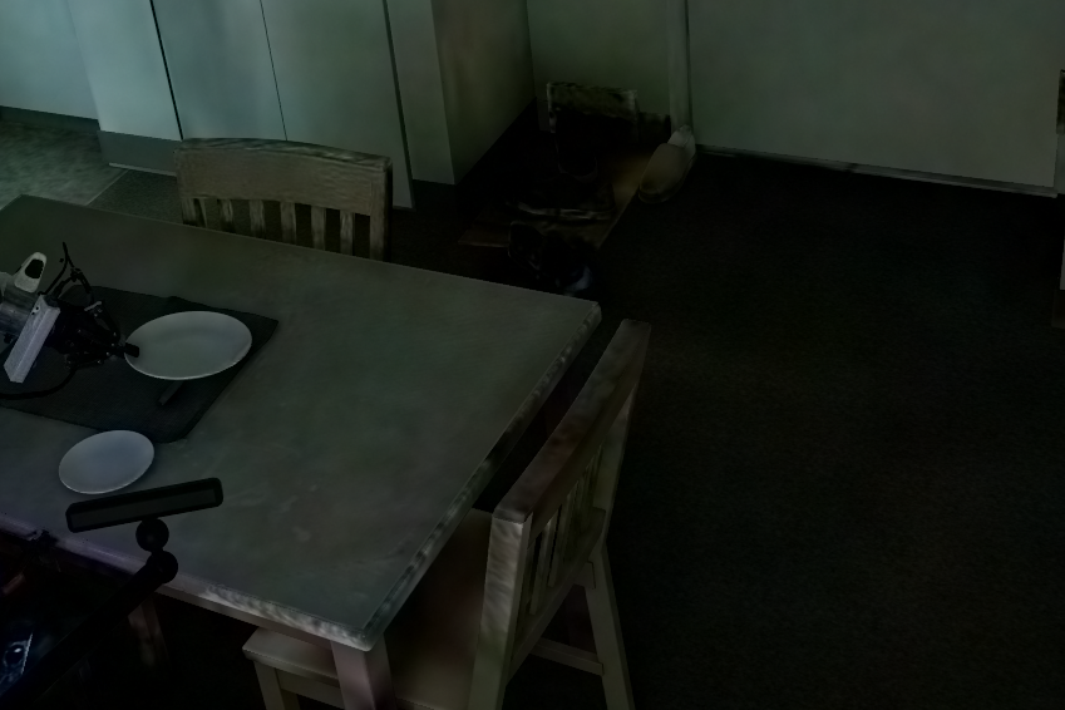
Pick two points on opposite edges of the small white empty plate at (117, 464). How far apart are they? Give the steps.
Real span ≈ 13.9 cm
Opposite edges: (60, 477), (152, 446)
Span in pixels = sqrt((152 - 60)^2 + (477 - 446)^2) = 97 px
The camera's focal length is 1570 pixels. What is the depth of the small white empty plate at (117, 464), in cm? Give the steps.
Depth = focal length * real span / span in pixels = 1570 * 13.9 / 97 = 225.0 cm
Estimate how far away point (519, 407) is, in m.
2.277
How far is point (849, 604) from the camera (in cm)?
286.6
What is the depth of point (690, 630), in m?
2.867
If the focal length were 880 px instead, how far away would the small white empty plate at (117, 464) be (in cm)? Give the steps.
Depth = focal length * real span / span in pixels = 880 * 13.9 / 97 = 126.1 cm
